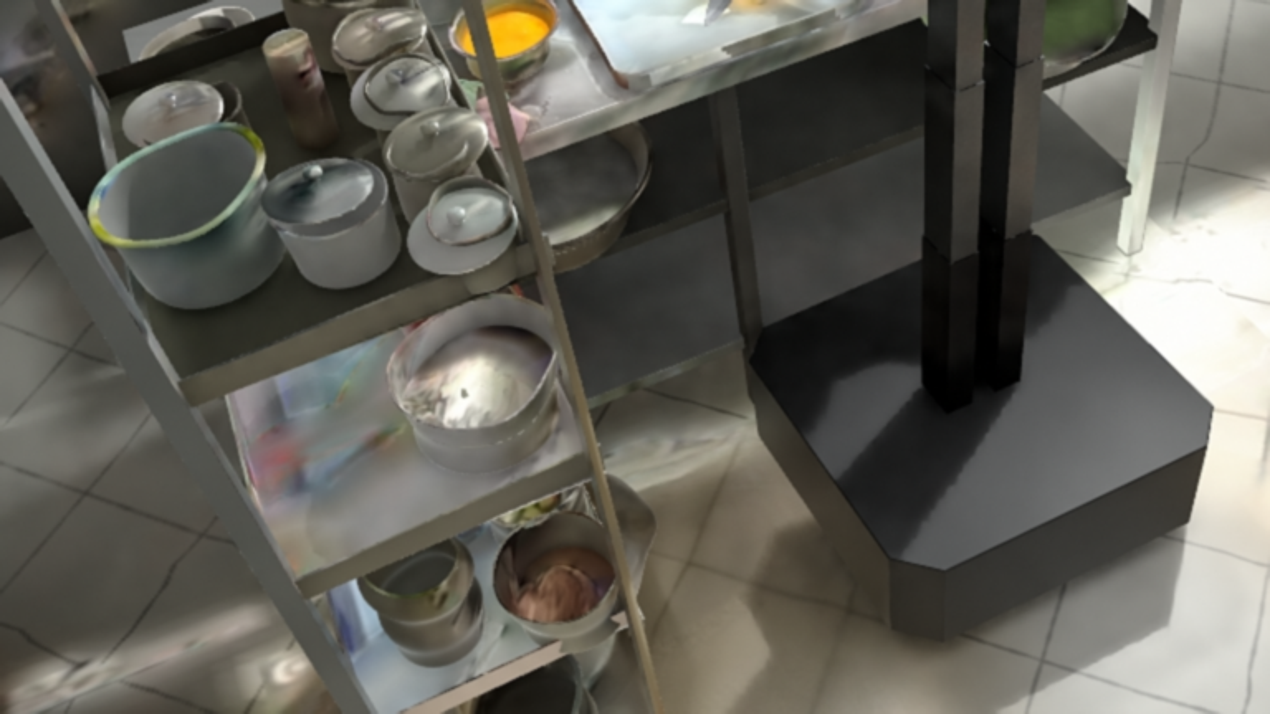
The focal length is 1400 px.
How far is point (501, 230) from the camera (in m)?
1.355
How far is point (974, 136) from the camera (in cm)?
193.6
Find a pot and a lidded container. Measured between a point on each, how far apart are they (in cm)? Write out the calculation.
Pot: pixel (220, 240), depth ≈ 138.1 cm
Lidded container: pixel (379, 90), depth ≈ 151.5 cm
Gap in the image plane ≈ 21.8 cm
Depth gap = 151.5 - 138.1 = 13.4 cm
Total distance = √(gap in the image plane² + depth gap²) = √(21.8² + 13.4²) = 25.6 cm
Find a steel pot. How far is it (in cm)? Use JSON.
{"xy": [399, 380], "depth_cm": 170.0}
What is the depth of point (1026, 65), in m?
1.886
